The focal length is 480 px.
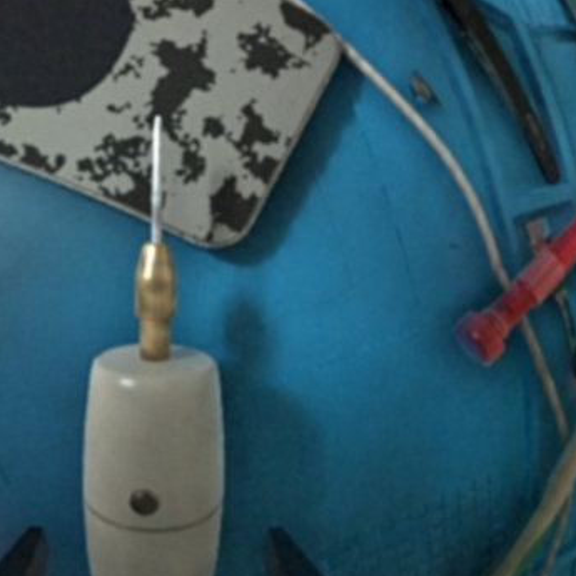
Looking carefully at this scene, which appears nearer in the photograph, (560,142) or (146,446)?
(146,446)

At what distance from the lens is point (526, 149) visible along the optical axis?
14.6 cm

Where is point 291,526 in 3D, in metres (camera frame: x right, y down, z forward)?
(0.004, 0.075, 0.139)

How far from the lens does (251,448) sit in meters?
0.13

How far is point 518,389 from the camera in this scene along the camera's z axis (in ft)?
0.51

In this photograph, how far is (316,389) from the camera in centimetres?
13.5

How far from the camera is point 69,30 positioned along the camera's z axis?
0.10 metres

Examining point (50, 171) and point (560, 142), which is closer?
point (50, 171)

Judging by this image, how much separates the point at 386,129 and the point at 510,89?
4.7cm

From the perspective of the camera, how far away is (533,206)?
14.2cm

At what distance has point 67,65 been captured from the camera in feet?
0.34

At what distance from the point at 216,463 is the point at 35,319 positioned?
62 mm

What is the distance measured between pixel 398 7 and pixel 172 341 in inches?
4.81

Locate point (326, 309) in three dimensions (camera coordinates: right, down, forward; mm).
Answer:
(11, 6, 134)

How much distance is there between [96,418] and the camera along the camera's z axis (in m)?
0.09

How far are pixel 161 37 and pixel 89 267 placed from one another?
2.49 inches

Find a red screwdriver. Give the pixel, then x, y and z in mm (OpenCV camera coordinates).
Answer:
[526, 288], at (71, -4, 133)

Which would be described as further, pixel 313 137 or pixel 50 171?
pixel 313 137
